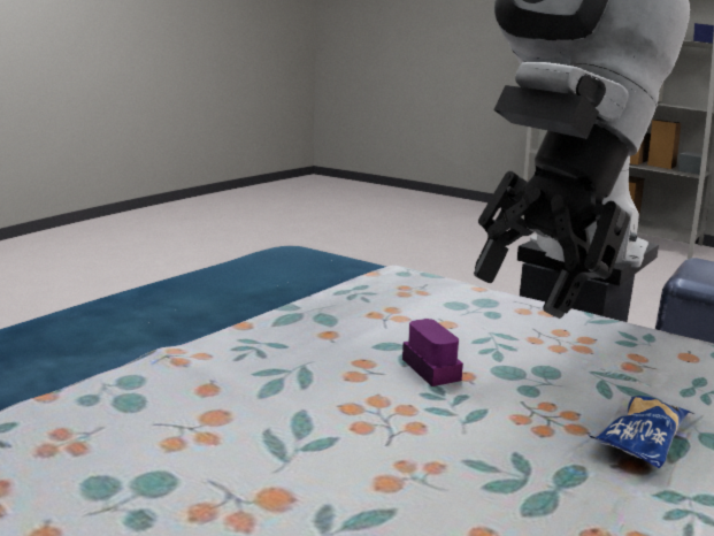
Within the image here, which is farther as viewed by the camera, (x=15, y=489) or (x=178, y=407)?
(x=178, y=407)

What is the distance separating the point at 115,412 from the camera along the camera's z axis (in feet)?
1.68

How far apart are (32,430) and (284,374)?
0.777ft

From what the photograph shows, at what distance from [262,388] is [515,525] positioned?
266 millimetres

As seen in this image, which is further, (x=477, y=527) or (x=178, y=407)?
(x=178, y=407)

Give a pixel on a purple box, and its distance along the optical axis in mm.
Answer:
(440, 349), 563 mm

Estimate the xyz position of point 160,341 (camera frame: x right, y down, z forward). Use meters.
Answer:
(-0.211, 0.077, 0.660)

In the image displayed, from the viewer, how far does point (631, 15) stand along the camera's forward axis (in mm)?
486

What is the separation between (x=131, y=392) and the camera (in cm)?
54.7

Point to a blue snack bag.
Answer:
[653,443]

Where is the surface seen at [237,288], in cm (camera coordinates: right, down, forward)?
(-15.6, 2.6, 82.1)

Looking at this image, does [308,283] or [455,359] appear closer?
[455,359]

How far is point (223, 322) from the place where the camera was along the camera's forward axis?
0.71 m

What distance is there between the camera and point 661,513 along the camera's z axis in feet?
1.25

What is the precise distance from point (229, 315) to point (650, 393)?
0.47 m

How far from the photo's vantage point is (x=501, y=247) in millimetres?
578

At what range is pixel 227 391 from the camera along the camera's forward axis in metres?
0.55

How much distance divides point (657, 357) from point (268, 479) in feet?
1.42

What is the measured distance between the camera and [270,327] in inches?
27.54
